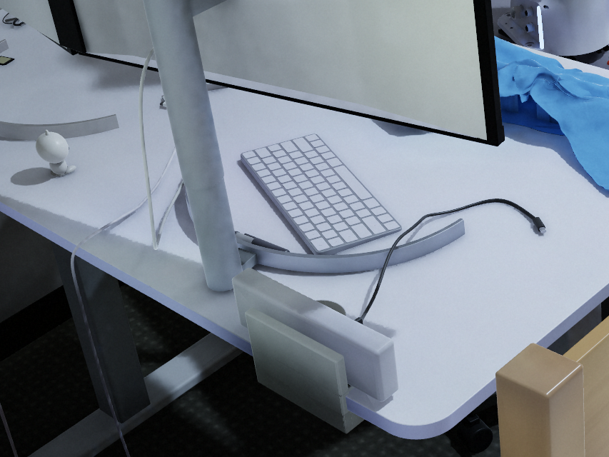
| the point at [546, 335] z-depth (m) | 1.37 |
| spatial distance the point at [330, 453] to the point at [434, 319] (m) | 1.24 |
| closest between the black cable at [536, 221] and the point at [471, 452] | black cable at [536, 221] |
| closer: the point at [131, 34] or the point at [330, 453] | point at [131, 34] |
